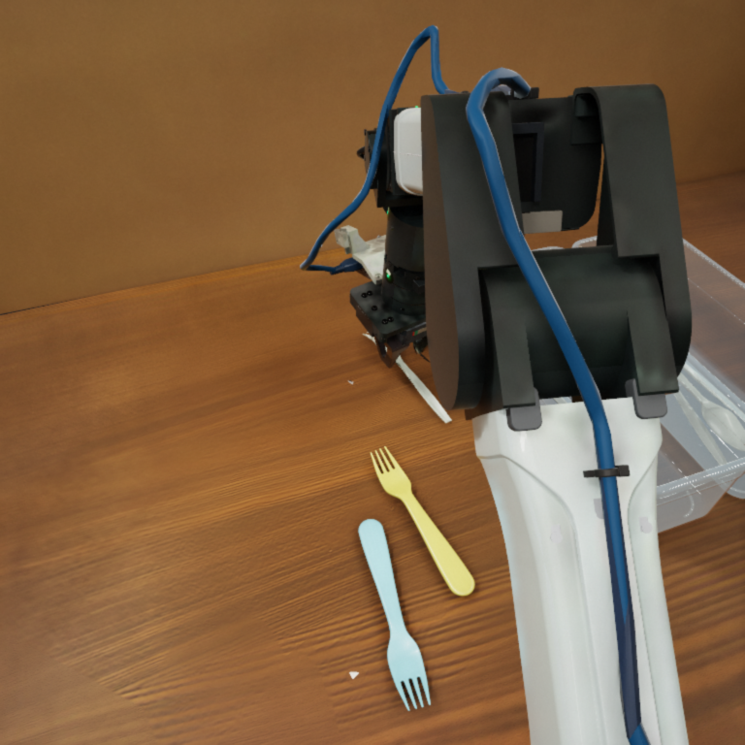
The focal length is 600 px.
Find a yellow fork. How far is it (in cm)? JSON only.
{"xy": [455, 582], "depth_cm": 48.9}
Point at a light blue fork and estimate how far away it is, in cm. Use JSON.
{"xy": [404, 662], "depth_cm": 44.9}
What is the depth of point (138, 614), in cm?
47.9
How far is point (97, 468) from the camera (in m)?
0.581
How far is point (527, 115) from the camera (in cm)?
25.1
